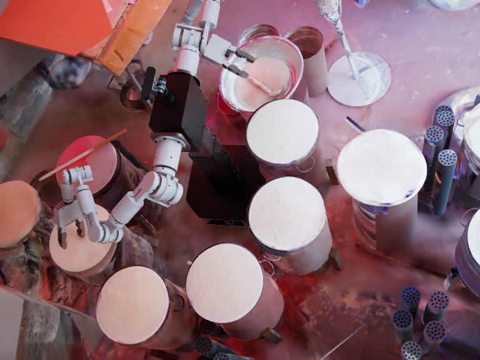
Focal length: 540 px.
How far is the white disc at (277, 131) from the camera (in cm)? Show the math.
Physical size ~ 38.6 cm
Endpoints: (247, 131), (318, 131)
Size in the image = 318 - 247 = 71 px
Depth = focal length * physical size / size in the image = 540 * 38.6 / 71 = 293.6 cm
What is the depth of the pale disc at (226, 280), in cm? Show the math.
Physical size ~ 38.4 cm
Endpoints: (196, 311), (252, 255)
Size in the image = sqrt((252 - 196)**2 + (311 - 255)**2) = 79 px
Depth = focal length * physical size / size in the image = 540 * 38.4 / 79 = 262.5 cm
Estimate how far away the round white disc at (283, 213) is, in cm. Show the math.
Physical size ~ 38.7 cm
Endpoints: (249, 222), (324, 203)
Size in the image = sqrt((324 - 249)**2 + (222 - 203)**2) = 77 px
Depth = focal length * physical size / size in the image = 540 * 38.7 / 77 = 271.4 cm
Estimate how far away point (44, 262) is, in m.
3.27
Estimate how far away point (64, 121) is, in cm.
434.5
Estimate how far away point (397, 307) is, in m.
3.18
